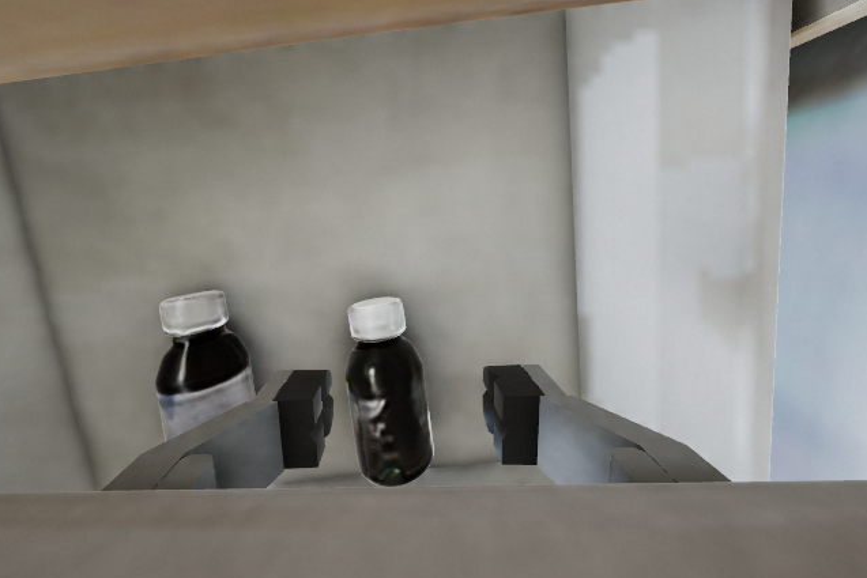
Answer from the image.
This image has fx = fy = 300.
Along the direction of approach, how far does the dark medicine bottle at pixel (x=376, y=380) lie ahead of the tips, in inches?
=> 2.5 inches forward.
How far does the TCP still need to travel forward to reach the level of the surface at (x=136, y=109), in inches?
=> Roughly 4.1 inches ahead of the tips.
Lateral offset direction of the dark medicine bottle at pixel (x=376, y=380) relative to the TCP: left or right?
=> Looks like left.
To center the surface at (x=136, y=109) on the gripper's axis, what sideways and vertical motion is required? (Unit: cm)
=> It's 15.7 centimeters to the left and 11.1 centimeters up in the gripper's frame.
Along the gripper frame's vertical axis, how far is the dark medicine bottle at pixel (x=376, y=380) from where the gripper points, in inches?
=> You'd move 1.4 inches down.
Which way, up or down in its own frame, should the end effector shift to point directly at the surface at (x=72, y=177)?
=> It's up in the gripper's frame.
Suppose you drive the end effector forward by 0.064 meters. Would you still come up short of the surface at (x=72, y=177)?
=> yes
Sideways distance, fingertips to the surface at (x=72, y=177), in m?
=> 0.200 meters to the left.
